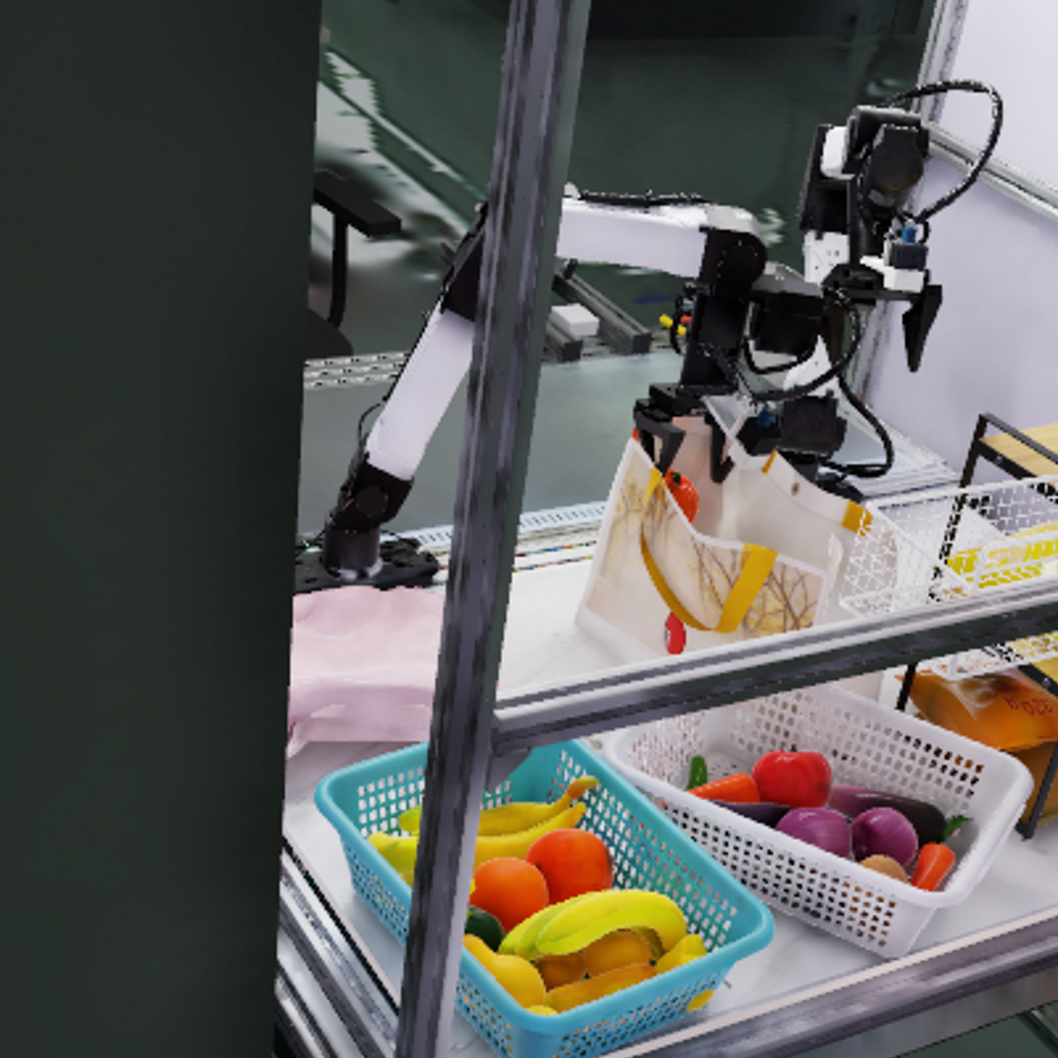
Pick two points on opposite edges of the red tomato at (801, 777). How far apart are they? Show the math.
Physical size ≈ 7.4 cm
Edges: (751, 777), (830, 777)
Size in the image = 830 − 751 = 79 px
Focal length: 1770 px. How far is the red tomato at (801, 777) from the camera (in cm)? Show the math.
Distance = focal length × physical size / size in the image = 1770 × 7.4 / 79 = 165.8 cm
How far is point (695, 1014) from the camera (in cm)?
148.8
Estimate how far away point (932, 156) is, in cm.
233.2
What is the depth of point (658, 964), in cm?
147.8
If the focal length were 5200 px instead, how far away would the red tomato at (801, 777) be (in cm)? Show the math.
Distance = focal length × physical size / size in the image = 5200 × 7.4 / 79 = 487.1 cm
